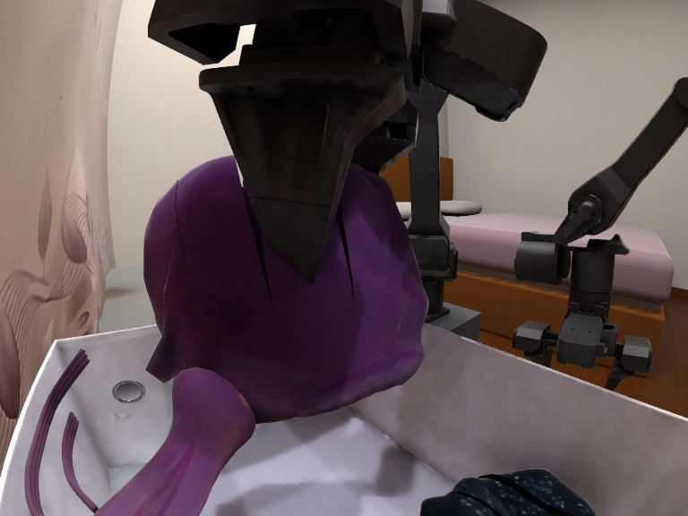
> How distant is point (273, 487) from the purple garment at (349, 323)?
16.2 centimetres.
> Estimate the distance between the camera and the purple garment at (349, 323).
11.7 centimetres.
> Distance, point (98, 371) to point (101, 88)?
110.2 centimetres.
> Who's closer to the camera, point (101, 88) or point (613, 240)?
Point (613, 240).
